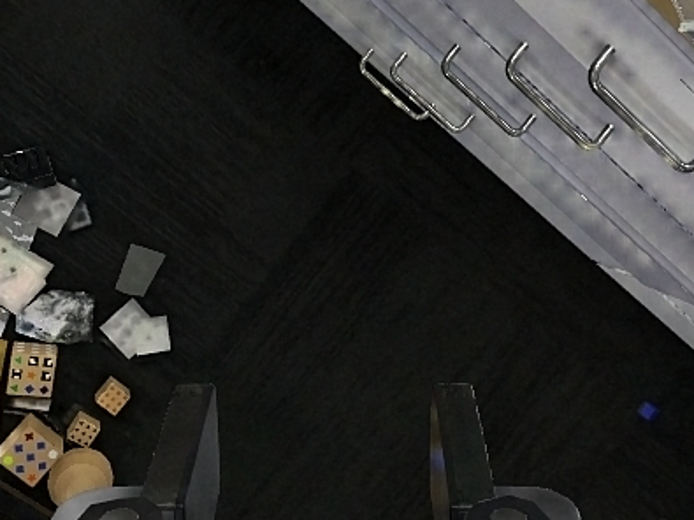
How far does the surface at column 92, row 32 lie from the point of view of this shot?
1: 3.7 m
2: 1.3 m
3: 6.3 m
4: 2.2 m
2
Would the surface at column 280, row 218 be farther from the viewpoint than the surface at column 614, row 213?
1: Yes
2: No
1
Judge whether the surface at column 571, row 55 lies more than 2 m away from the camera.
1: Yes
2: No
2
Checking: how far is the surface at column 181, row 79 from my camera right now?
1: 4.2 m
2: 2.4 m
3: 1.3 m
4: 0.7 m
3
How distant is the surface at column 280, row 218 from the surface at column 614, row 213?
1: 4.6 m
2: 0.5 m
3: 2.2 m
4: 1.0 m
2
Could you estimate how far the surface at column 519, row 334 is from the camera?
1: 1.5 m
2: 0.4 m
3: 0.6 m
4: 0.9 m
1
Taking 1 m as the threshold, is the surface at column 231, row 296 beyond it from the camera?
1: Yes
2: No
1
